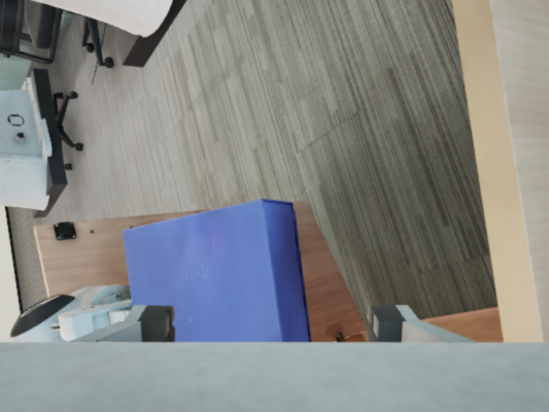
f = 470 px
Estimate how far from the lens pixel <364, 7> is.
The estimated depth of pixel <364, 7> from the camera is 135.2 centimeters.
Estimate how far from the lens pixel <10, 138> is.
The estimated depth of pixel <10, 138> from the camera is 71.4 centimeters.
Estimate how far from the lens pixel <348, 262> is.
The estimated depth of pixel <348, 262> from the camera is 147.4 centimeters.
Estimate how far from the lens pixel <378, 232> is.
The estimated depth of pixel <378, 232> from the camera is 137.3 centimeters.
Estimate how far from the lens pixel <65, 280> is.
The estimated depth of pixel <65, 280> from the camera is 99.2 centimeters.
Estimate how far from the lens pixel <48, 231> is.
The estimated depth of pixel <48, 231> from the camera is 103.1 centimeters.
